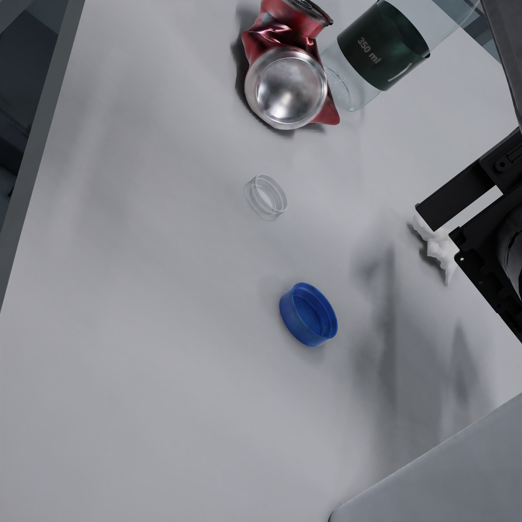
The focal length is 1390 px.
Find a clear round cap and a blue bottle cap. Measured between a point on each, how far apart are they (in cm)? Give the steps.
Clear round cap: pixel (259, 194), depth ≈ 90.8 cm
Blue bottle cap: pixel (319, 322), depth ≈ 89.6 cm
Difference across the image ≈ 9.2 cm
Depth difference = 90.8 − 89.6 = 1.2 cm
Straight-line distance = √(difference across the image² + depth difference²) = √(9.2² + 1.2²) = 9.3 cm
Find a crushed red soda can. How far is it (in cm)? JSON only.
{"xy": [285, 50], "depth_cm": 96.9}
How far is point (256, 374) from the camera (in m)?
0.820
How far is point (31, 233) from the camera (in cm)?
74.2
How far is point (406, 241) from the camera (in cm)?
104.9
